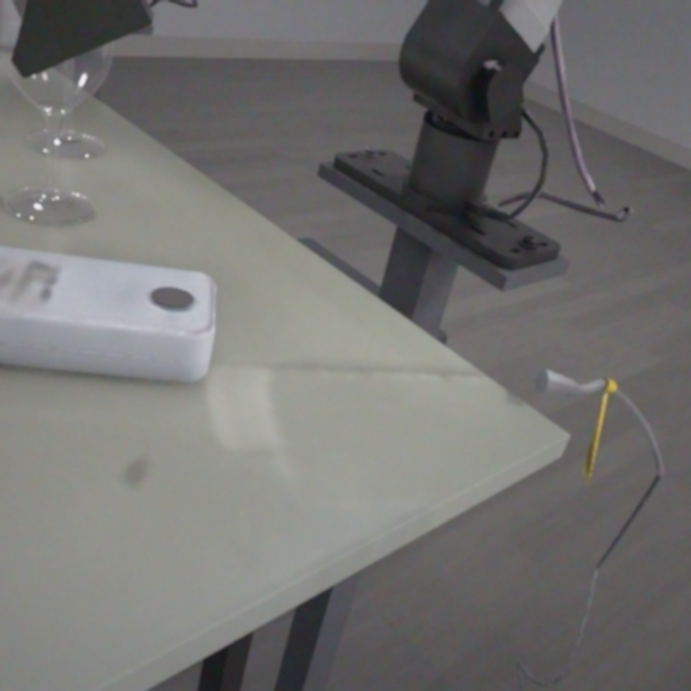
Question: From the camera, how far is the light grey cord @ 552,382? Measure in millimetres. Leave out the unit.
Answer: 436

Question: How much extra distance from the camera does the point at 617,570 have compared with the point at 93,572? Measure in millimetres. Leave out the unit.
Answer: 1160

Question: checking depth order, the point at 143,235 or the white rectangular box @ 64,321 nearer the camera?
Answer: white rectangular box @ 64,321

Question: How much depth separates the point at 196,313 from the point at 485,352? Measure in millimetres. Leave out the unit.
Answer: 1613

Question: Estimate the distance from the camera to the point at 57,280. Measure in millimetres. Leave out the unit.
Answer: 392

Question: From this vantage point, how far off is the point at 176,544? Measure in millimetres. Leave out the unit.
Answer: 307

